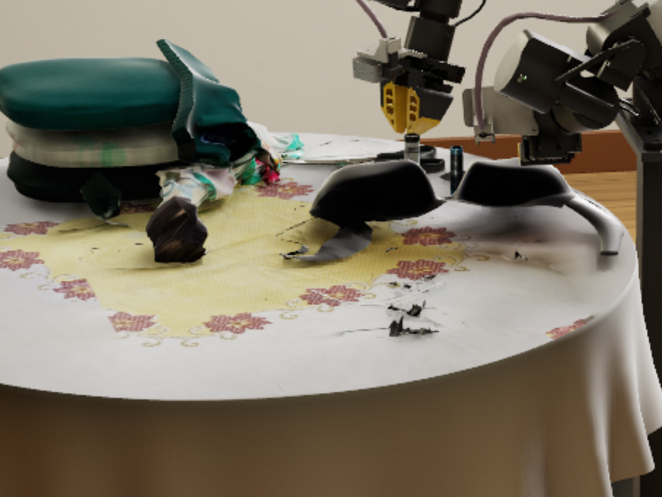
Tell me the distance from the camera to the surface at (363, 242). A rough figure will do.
418 cm
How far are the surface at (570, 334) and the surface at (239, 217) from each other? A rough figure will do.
54 cm
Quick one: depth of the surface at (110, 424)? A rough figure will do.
375 cm
